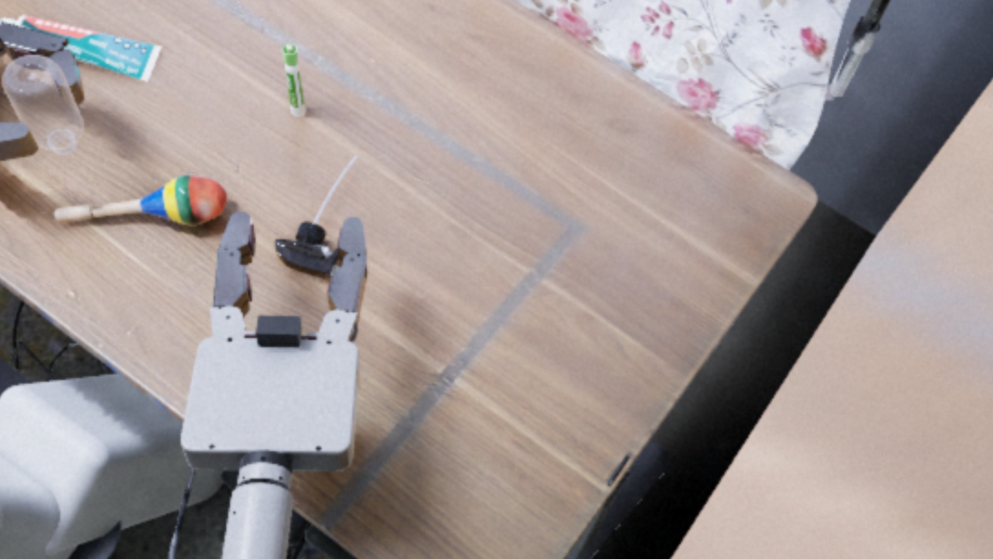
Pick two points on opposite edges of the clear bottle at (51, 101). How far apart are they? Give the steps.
Actual size ≈ 6.0 cm
Endpoints: (19, 118), (71, 92)
Size in pixels = sqrt((71 - 19)^2 + (118 - 92)^2) = 58 px
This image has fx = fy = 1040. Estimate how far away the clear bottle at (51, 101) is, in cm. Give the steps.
Depth = focal length * actual size / size in pixels = 1040 * 6.0 / 58 = 107.6 cm
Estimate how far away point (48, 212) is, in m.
1.238
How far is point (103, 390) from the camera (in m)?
1.699
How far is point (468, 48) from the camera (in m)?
1.449
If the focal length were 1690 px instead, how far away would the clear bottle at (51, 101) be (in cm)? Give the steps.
Depth = focal length * actual size / size in pixels = 1690 * 6.0 / 58 = 174.8 cm
